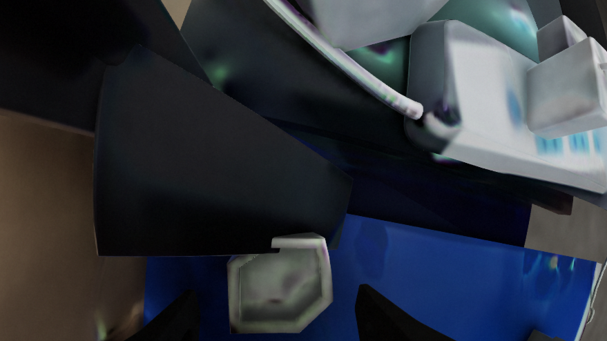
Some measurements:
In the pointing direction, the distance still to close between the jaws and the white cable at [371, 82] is 7.5 centimeters.
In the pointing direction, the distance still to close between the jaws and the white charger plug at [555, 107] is 3.1 centimeters.
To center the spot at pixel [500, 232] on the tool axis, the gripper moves 17.4 centimeters right and 2.4 centimeters down.
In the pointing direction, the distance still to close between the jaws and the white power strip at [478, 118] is 5.1 centimeters.
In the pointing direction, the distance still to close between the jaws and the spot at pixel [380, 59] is 10.4 centimeters.
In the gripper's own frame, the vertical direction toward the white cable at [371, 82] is up.
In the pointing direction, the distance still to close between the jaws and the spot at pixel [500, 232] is 6.8 centimeters.
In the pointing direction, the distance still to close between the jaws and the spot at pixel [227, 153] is 0.8 centimeters.
